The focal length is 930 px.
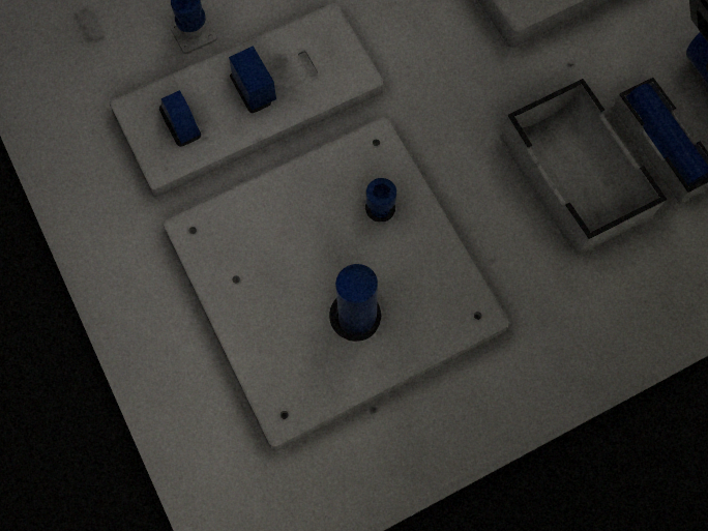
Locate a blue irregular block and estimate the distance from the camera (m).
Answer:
(262, 84), 0.408 m

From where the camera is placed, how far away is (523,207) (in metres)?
0.412

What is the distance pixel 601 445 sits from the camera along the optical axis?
0.382 metres

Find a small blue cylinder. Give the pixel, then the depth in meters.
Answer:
(383, 196), 0.390 meters

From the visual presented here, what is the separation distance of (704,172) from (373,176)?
143 mm

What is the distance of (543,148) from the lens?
16.55 inches

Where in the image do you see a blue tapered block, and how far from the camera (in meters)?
(178,102), 0.404 meters

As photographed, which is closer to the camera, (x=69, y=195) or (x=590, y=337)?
(x=590, y=337)

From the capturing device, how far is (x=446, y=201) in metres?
0.413

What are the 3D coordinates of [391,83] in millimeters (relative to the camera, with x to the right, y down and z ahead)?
(18, -85, 434)

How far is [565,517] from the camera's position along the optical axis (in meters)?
0.373

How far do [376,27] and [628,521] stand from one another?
25.0cm

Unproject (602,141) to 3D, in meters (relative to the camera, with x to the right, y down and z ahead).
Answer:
(0.110, -0.055, 0.412)

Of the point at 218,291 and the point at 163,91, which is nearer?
the point at 218,291

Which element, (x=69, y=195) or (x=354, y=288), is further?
(x=69, y=195)

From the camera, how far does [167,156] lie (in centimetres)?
41.3

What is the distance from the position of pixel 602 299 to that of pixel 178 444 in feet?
0.619

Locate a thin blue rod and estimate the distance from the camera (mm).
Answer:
[644,107], 413 mm

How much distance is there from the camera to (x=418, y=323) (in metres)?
0.385

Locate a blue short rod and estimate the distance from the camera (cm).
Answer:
(353,294), 34.7 cm

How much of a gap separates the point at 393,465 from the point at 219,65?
19.8cm

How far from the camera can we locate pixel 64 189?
1.369 feet
